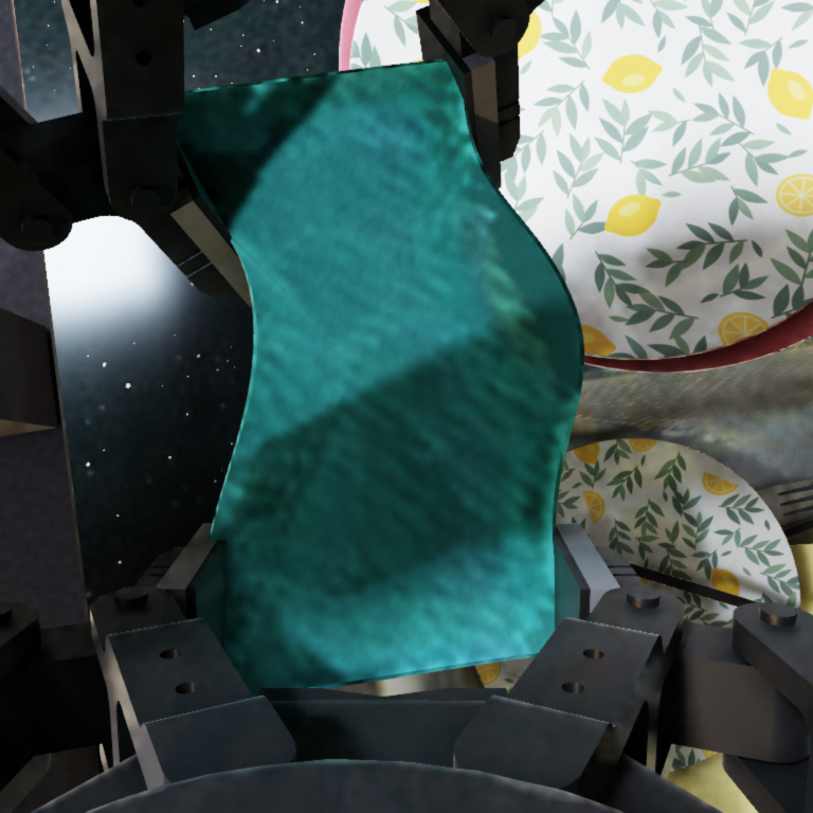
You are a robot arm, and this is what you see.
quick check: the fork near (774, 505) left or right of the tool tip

right

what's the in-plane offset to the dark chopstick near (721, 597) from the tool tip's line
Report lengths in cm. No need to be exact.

right by 19 centimetres; down by 14 centimetres

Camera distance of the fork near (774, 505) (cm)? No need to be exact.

approximately 54 centimetres

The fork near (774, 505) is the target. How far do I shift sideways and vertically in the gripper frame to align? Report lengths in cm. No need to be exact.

right by 23 centimetres; down by 10 centimetres

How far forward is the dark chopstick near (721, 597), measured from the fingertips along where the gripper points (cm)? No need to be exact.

approximately 32 centimetres

